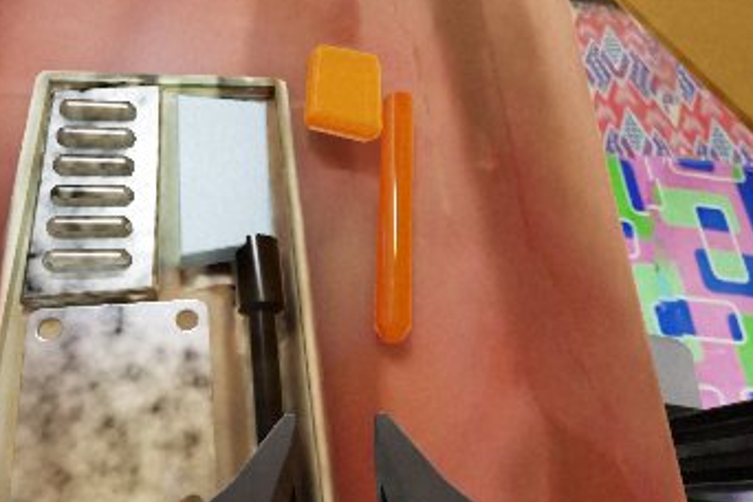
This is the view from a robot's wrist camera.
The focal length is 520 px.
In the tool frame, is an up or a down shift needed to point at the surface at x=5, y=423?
down
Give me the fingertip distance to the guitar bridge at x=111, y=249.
0.085m
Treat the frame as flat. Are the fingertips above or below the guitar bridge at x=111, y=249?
below
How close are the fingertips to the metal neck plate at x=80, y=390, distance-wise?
0.073m
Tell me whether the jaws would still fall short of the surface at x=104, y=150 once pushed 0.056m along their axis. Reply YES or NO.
YES
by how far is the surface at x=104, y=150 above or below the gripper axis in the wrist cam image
0.046m up
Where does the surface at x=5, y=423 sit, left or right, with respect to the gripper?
left
